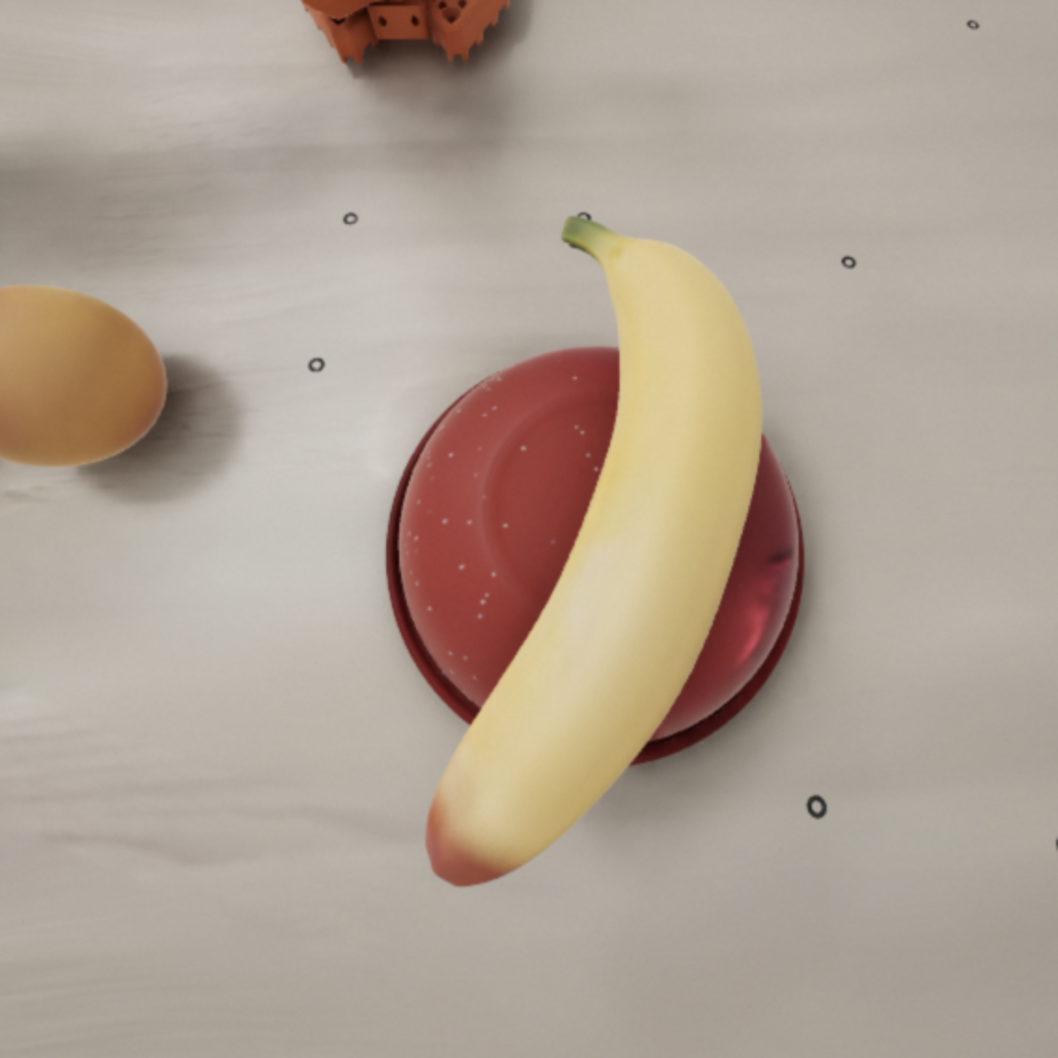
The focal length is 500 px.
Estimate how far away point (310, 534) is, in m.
0.200
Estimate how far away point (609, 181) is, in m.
0.257
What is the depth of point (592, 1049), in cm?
15.7
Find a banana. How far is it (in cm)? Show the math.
Location: (637, 521)
Opposite edges: (544, 850), (683, 250)
Size in pixels = sqrt((683 - 544)^2 + (850 - 250)^2) = 616 px
Real size ≈ 14.8 cm
Depth = focal length * real size / size in pixels = 500 * 14.8 / 616 = 12.0 cm
